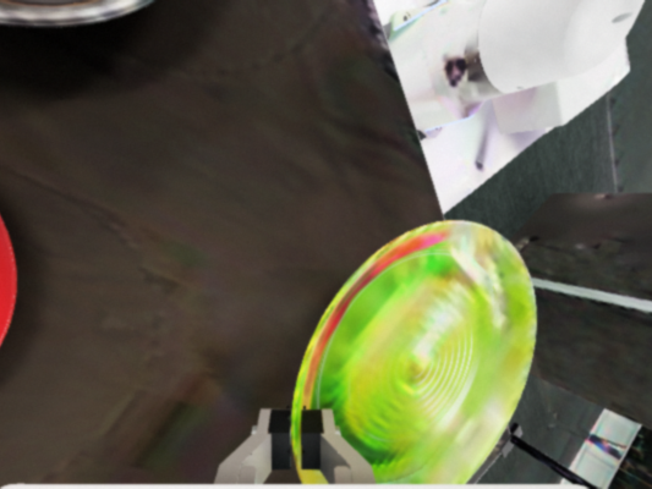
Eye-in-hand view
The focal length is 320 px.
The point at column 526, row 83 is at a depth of 36.0 centimetres.
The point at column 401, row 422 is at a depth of 20.9 centimetres.
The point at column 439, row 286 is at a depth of 20.5 centimetres.
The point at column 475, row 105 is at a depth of 43.2 centimetres.
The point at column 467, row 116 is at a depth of 45.1 centimetres.
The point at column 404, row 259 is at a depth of 18.5 centimetres.
